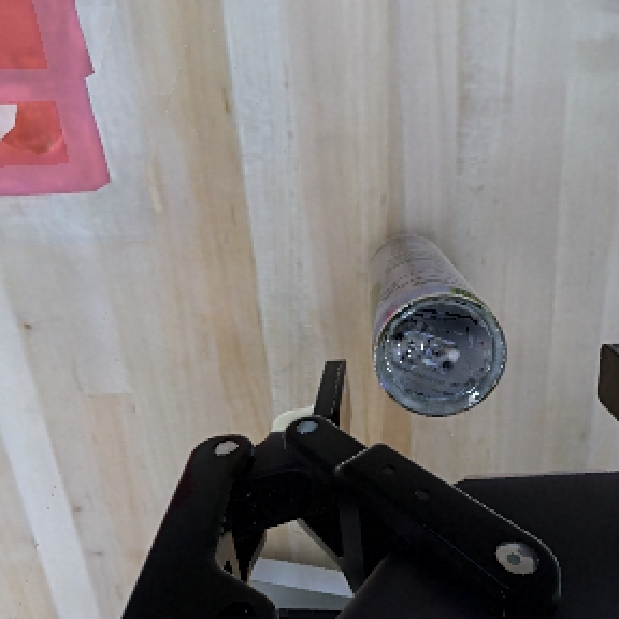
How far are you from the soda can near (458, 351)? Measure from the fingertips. 0.8 centimeters
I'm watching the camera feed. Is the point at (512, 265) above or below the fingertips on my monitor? above
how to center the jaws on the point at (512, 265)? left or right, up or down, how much 6.0 centimeters to the right and 0.2 centimeters up
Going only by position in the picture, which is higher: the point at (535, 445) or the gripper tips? the gripper tips
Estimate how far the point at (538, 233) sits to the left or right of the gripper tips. 7.5 centimeters to the right
